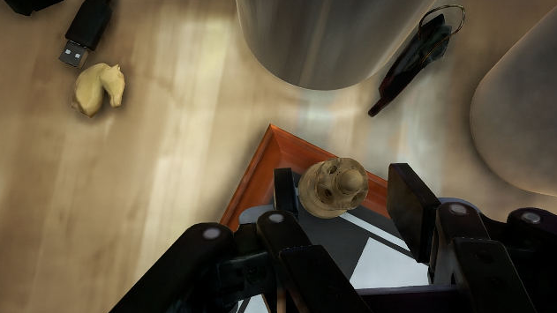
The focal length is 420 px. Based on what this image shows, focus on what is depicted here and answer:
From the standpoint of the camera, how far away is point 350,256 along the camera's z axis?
206 mm

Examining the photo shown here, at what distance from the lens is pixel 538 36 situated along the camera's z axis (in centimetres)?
16.8

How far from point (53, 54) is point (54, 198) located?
0.270 ft

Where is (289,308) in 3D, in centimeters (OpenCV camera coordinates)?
(0.3, 3.6, 9.8)

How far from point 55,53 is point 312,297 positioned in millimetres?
223

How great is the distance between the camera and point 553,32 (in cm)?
15.6

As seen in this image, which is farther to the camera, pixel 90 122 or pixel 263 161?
pixel 90 122

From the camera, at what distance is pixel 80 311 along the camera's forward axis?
0.220 meters

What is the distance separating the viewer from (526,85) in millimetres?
169

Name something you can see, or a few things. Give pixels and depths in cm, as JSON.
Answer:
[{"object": "light wooden chessman", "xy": [339, 191], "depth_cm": 15.4}, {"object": "dark tapered accessory", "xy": [399, 76], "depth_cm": 23.5}, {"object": "black usb cable", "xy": [77, 61], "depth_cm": 23.2}]

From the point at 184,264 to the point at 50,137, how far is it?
171 millimetres

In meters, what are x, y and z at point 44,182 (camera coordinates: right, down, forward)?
(-0.128, 0.014, 0.229)

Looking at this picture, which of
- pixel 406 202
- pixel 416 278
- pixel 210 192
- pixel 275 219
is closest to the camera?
pixel 275 219

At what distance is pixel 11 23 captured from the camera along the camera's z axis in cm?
24.1

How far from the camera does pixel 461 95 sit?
0.786 feet

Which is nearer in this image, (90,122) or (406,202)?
(406,202)

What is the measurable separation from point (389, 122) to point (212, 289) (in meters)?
0.159

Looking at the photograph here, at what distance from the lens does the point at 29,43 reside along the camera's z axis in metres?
0.239
